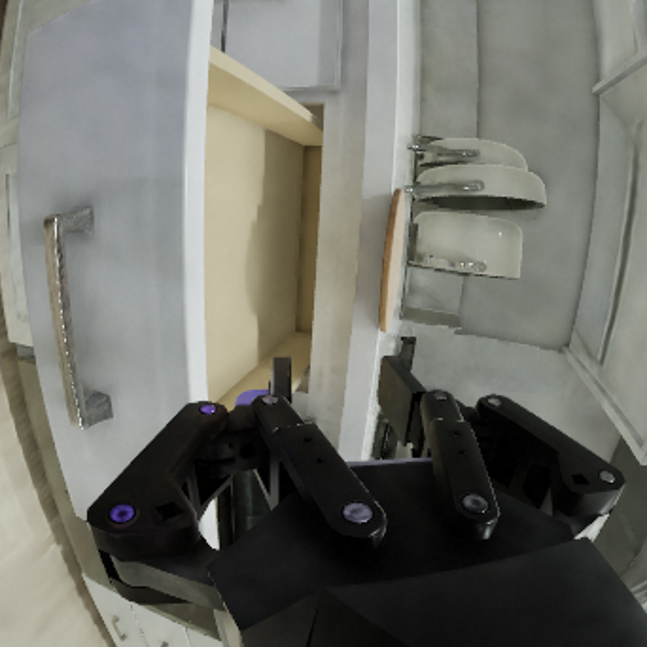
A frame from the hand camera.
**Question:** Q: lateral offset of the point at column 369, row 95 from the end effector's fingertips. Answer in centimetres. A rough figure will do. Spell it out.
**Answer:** Ten centimetres right.

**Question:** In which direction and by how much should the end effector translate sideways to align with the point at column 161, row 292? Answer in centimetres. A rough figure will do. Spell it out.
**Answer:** Nine centimetres left.

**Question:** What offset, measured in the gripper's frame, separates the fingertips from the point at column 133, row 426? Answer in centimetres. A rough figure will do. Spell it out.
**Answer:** Twelve centimetres left, eight centimetres down and eight centimetres forward.

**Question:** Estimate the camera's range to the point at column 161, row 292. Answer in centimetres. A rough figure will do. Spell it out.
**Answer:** Twenty-three centimetres.

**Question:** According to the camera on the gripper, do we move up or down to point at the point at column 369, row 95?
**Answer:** Up.

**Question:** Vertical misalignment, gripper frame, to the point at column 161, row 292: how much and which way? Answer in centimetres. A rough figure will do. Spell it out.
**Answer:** Two centimetres up.

